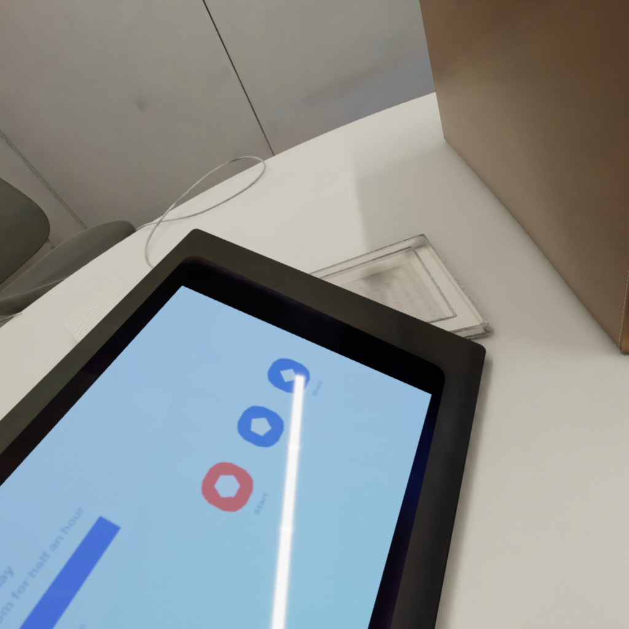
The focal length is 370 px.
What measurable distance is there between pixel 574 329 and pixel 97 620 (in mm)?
264

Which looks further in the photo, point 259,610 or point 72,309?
point 72,309

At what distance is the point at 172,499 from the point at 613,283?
22.6 centimetres

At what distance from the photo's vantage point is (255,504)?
0.156 metres

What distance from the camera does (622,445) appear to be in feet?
0.551

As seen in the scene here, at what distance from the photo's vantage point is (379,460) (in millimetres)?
172

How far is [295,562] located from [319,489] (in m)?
0.029

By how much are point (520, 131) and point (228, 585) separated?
0.286m

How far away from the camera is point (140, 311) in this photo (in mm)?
206

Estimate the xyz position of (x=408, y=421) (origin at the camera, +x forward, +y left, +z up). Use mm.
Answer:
(184, -47, -53)

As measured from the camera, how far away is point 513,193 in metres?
0.284

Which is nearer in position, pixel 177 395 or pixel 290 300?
pixel 177 395

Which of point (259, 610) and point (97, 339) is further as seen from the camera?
point (97, 339)

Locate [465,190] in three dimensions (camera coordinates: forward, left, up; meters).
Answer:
(0.368, -0.150, 0.123)

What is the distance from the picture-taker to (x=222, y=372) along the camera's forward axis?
18.9cm

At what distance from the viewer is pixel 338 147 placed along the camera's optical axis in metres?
0.596

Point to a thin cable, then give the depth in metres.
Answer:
(258, 177), 0.622 metres

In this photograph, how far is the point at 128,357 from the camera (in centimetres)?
18.9
